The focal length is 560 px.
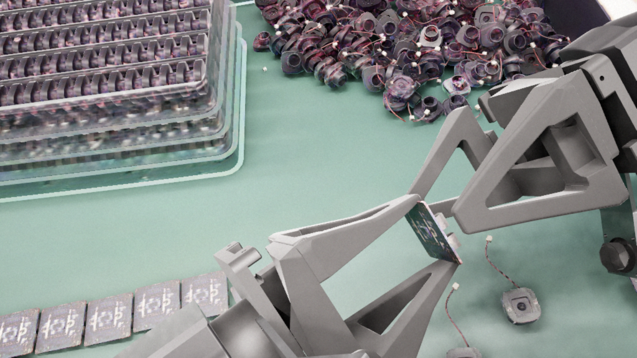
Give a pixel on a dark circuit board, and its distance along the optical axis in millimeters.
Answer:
[433, 230], 287 millimeters

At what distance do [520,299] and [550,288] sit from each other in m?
0.033

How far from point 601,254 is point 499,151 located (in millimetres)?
119

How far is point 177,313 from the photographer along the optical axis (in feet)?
0.896

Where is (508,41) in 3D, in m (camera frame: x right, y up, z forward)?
(0.183, 0.132, 0.535)

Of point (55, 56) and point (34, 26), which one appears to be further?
point (34, 26)

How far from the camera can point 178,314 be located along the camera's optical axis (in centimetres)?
27.0

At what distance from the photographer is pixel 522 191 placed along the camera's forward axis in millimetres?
348

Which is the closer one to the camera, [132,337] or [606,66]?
[606,66]

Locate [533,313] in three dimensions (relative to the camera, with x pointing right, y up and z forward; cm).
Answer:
(15.3, -9.6, 39.6)

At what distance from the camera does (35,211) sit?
0.519 m

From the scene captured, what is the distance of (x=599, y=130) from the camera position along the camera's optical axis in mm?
261

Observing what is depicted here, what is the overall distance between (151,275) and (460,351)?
25.4 centimetres

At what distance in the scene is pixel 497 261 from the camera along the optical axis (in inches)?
17.24

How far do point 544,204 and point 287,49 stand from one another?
0.377 m

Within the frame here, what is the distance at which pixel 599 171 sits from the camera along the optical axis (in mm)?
261

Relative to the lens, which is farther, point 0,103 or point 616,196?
point 0,103

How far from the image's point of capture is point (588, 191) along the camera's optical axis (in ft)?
0.864
